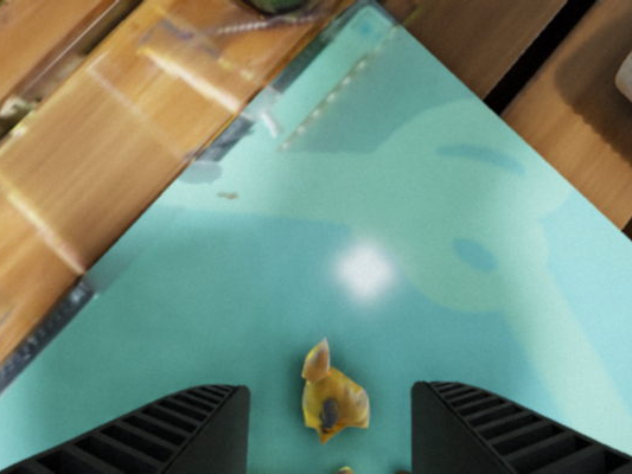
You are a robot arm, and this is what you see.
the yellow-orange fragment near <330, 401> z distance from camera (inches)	3.4
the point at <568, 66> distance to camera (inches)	4.2
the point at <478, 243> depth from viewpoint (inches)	3.9
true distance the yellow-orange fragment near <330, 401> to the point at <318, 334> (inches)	0.8
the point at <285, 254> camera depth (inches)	4.0
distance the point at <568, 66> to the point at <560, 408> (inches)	5.3
